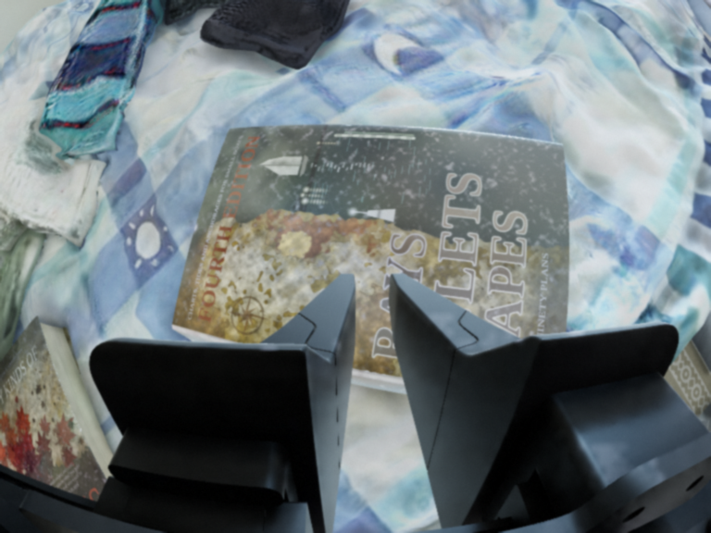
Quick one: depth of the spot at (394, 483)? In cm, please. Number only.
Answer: 20.9
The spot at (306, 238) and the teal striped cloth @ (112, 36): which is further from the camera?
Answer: teal striped cloth @ (112, 36)
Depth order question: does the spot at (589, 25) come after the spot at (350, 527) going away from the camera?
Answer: yes
